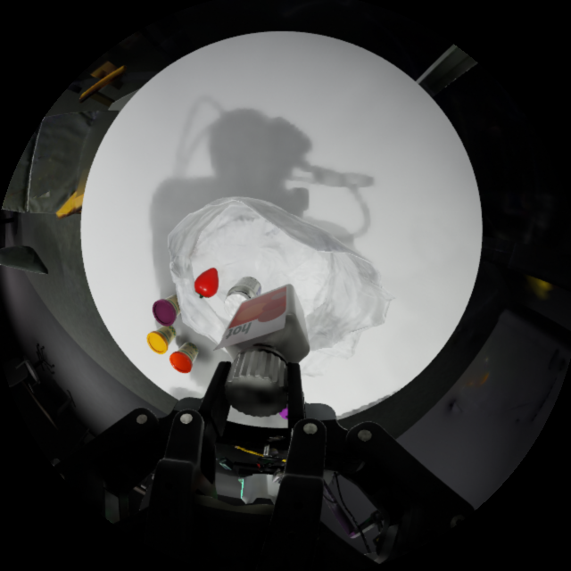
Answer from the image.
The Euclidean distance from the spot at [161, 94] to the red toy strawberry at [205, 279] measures 43.7cm.
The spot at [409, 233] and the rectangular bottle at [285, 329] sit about 32.8cm from each other.
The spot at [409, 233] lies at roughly 31.7cm from the camera.
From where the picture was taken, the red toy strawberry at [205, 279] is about 31.2cm away.
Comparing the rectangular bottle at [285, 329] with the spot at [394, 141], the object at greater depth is the spot at [394, 141].
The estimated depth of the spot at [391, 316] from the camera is 36.3cm.
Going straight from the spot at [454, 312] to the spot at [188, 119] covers 70.4cm.
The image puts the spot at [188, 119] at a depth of 26.4cm.
